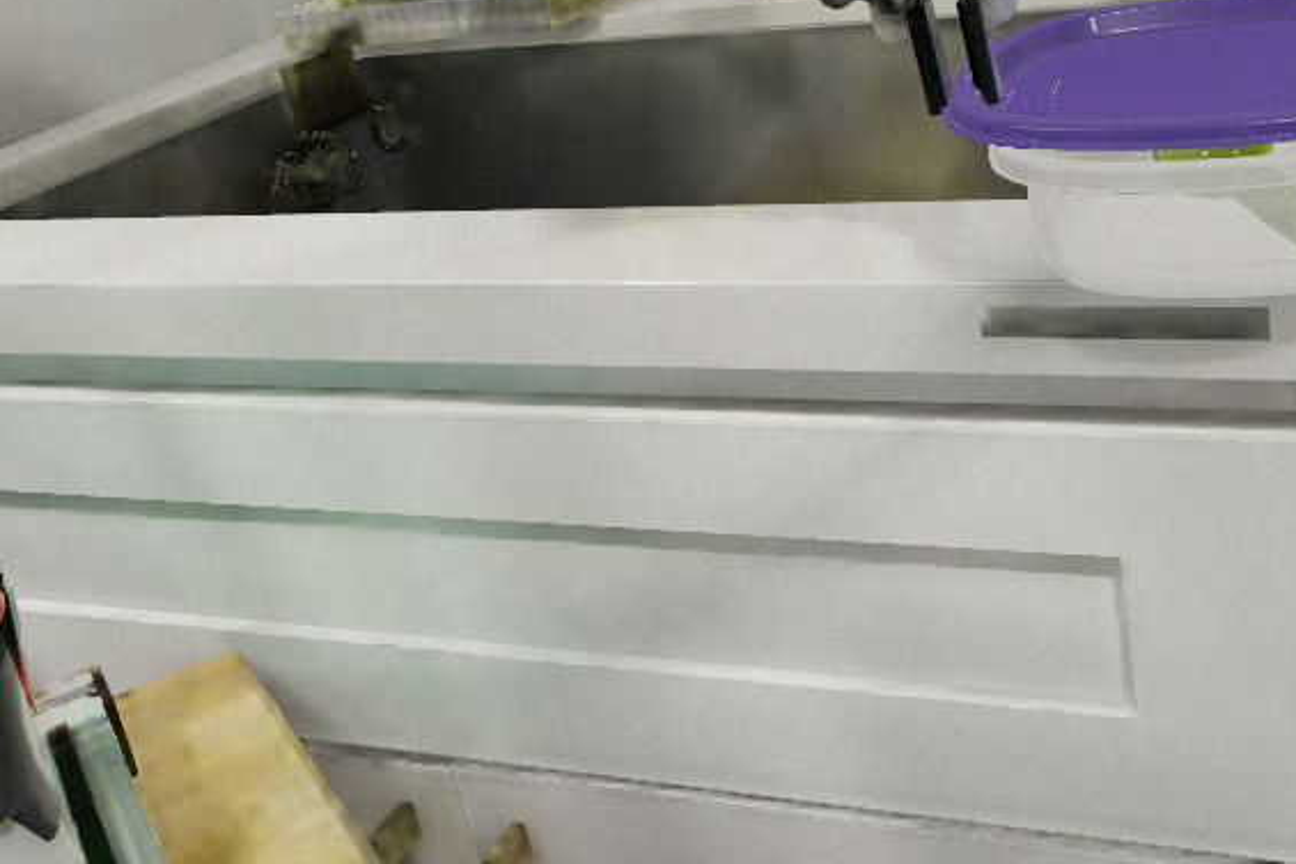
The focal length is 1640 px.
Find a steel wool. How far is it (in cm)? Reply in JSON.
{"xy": [326, 159], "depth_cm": 113.9}
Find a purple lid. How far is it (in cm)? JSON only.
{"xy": [1127, 92], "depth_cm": 53.9}
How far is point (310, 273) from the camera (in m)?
0.688
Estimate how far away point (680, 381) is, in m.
0.669
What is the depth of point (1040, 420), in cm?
59.6
